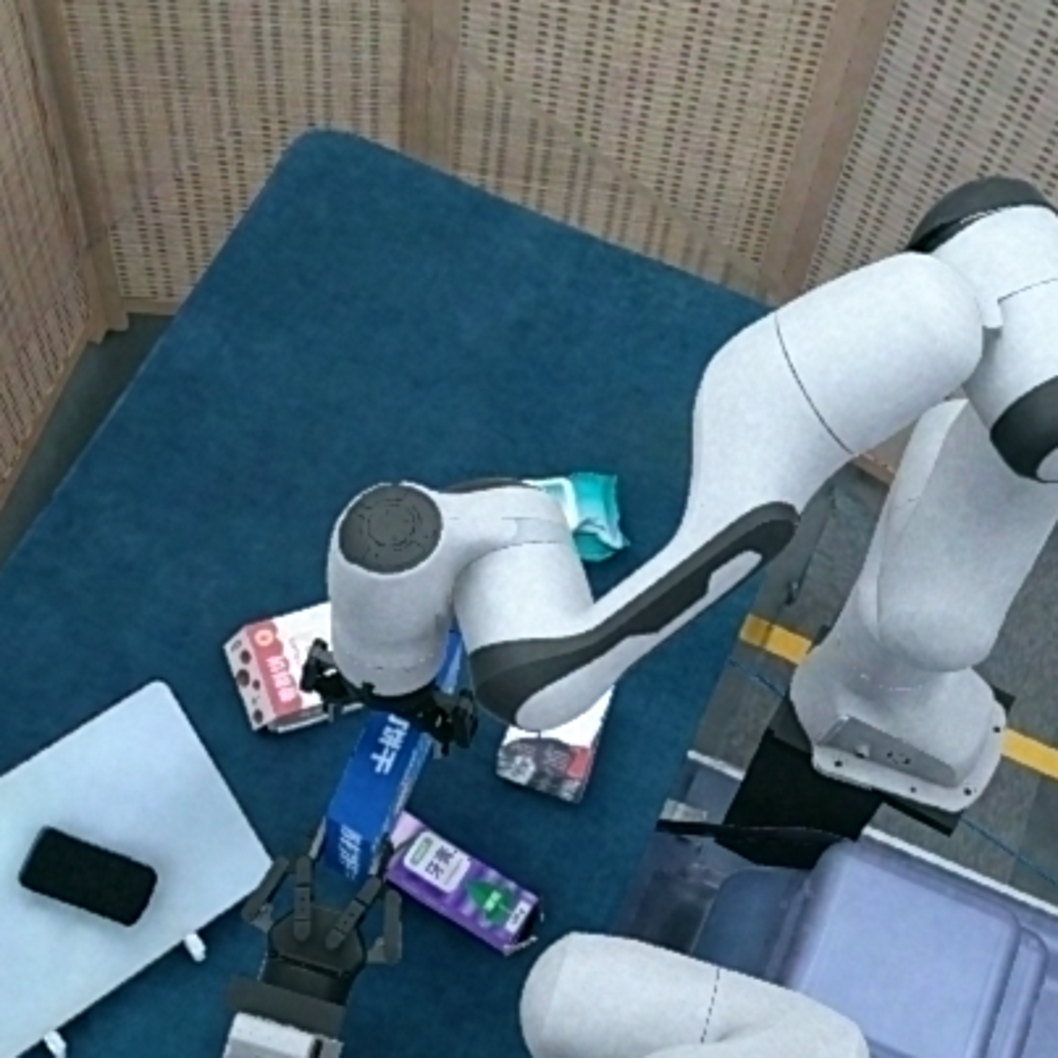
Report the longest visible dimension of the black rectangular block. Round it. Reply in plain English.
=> It measures roughly 0.1 m.
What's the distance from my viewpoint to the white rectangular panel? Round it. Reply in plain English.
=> It's about 1.5 m away.
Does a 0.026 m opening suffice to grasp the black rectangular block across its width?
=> No
